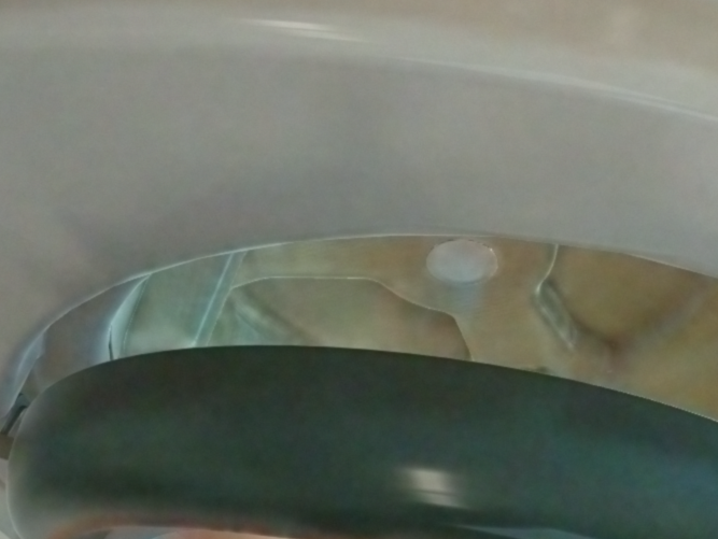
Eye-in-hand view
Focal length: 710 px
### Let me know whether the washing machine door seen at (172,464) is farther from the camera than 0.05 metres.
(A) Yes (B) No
A

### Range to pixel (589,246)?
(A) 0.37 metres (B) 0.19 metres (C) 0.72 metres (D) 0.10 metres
D

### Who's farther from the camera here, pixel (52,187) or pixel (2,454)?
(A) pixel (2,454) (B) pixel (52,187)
A

